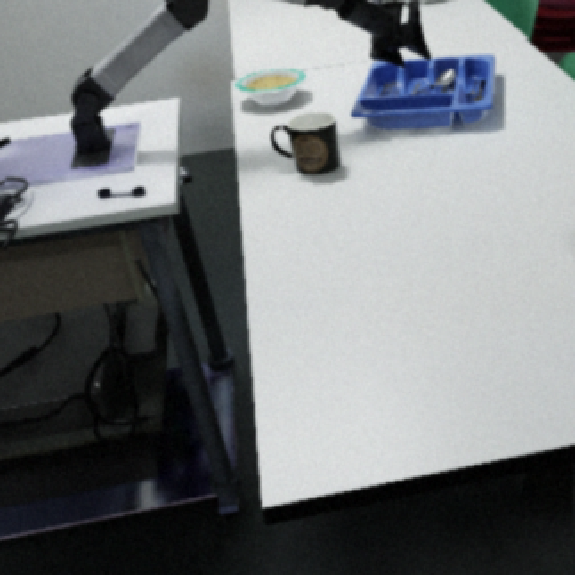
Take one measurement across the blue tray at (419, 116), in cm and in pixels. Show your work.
True size ≈ 28.2 cm
Opposite edges: (358, 97), (494, 88)
Size in pixels = √((494 - 358)² + (97 - 88)²) = 136 px
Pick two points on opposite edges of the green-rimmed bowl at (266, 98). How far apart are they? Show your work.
True size ≈ 14.2 cm
Opposite edges: (236, 90), (300, 84)
Size in pixels = √((300 - 236)² + (90 - 84)²) = 64 px
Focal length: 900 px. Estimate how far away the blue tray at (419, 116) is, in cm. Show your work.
Distance from the camera = focal length × true size / size in pixels = 900 × 28.2 / 136 = 186.6 cm
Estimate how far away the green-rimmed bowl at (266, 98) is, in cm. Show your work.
Distance from the camera = focal length × true size / size in pixels = 900 × 14.2 / 64 = 199.7 cm
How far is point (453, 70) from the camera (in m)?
2.009
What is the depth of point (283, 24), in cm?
263.5
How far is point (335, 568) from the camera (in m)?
1.807
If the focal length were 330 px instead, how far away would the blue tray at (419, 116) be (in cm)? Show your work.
Distance from the camera = focal length × true size / size in pixels = 330 × 28.2 / 136 = 68.4 cm
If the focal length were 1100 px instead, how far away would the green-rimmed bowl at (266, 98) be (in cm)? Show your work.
Distance from the camera = focal length × true size / size in pixels = 1100 × 14.2 / 64 = 244.1 cm
